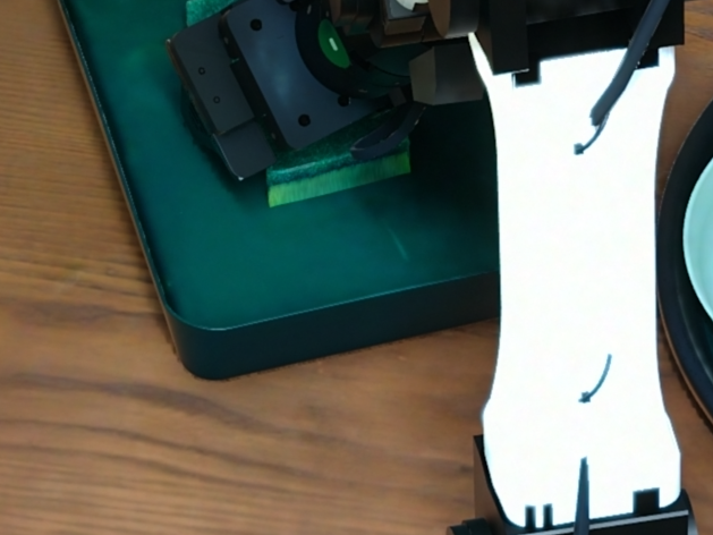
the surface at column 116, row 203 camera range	1.94m.
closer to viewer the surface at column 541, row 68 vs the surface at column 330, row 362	The surface at column 541, row 68.
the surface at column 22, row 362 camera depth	1.88m.
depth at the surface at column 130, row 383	1.87m.
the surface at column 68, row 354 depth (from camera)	1.88m.
